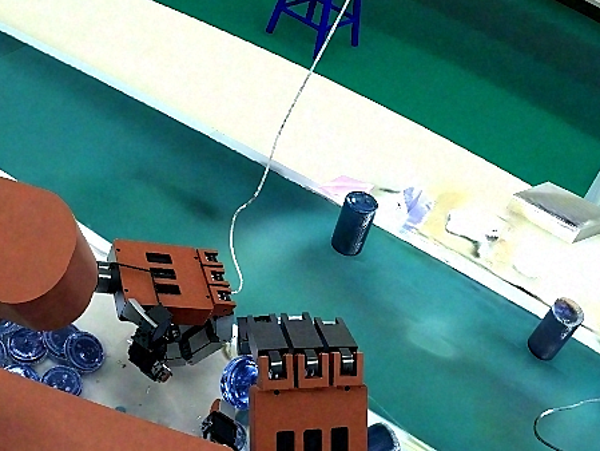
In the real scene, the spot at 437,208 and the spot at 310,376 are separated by 85 cm, point to point.
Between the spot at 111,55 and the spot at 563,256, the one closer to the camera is the spot at 563,256.
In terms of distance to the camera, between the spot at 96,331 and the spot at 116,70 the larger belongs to the spot at 116,70.
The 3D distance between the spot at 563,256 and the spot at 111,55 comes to 120 cm.
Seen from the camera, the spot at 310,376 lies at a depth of 64 cm.
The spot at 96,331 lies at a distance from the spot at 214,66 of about 88 cm.
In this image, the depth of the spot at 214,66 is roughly 166 cm.
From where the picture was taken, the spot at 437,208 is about 142 cm away.
